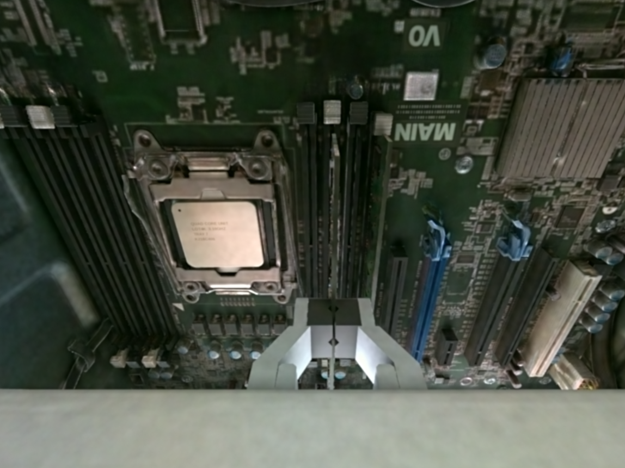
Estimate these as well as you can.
the point at (105,345) distance from the silver processor near (218,217): 13.3 cm.
camera range to the point at (417,325): 18.2 cm.
the silver processor near (218,217) depth value: 15.3 cm.
d_depth(the point at (573,217), the point at (103,456)): 8.8 cm.
the ram module near (335,217) depth from viewpoint: 9.6 cm.
est. distance the point at (516,410) to the point at (573,217): 13.0 cm.
the point at (516,410) z distance from camera: 7.0 cm.
